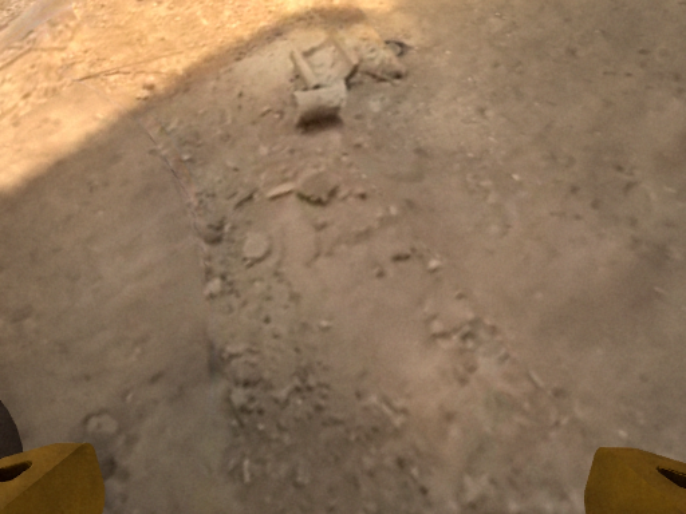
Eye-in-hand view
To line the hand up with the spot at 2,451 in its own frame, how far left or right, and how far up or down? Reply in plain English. Go 13.0 centimeters left and 8.7 centimeters down.
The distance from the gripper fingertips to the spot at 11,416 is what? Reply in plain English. I'd put it at 20.2 centimeters.
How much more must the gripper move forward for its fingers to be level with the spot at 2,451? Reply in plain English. About 8.7 centimeters along the axis.
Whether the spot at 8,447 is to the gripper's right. No.
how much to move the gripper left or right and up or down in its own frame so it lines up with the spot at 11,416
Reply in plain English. Go 14.1 centimeters left and 9.2 centimeters down.
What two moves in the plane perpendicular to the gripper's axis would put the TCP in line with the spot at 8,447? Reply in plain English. You'd move 13.1 centimeters left and 9.0 centimeters down.
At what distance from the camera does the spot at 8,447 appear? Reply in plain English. Roughly 21.6 centimeters from the viewpoint.
